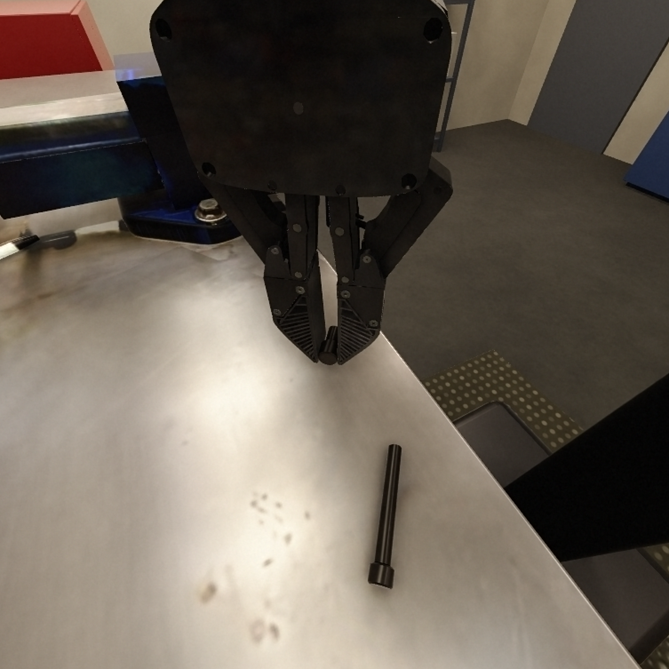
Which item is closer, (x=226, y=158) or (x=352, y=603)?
(x=226, y=158)

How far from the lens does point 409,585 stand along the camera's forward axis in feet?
0.484

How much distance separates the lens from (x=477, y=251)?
1.847 metres

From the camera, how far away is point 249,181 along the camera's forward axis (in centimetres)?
11.1

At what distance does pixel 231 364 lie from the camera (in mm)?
237

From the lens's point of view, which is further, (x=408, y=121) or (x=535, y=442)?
(x=535, y=442)

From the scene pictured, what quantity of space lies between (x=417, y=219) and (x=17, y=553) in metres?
0.256

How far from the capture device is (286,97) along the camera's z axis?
3.54 inches

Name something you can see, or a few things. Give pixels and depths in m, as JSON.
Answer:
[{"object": "long dark bolt", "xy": [378, 577], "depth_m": 0.140}]

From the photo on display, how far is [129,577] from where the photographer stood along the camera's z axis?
15.2 centimetres

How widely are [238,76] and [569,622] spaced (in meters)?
0.248

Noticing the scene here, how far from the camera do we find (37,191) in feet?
0.991

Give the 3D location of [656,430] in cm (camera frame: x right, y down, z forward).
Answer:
(37.4, 11.2, 35.1)

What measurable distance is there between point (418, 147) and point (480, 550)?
0.185 meters

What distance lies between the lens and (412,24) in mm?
74

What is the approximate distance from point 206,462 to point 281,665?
10.2cm

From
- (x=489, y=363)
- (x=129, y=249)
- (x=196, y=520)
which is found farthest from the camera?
(x=489, y=363)

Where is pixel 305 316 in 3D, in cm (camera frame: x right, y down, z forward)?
(-1.6, -1.0, 18.0)
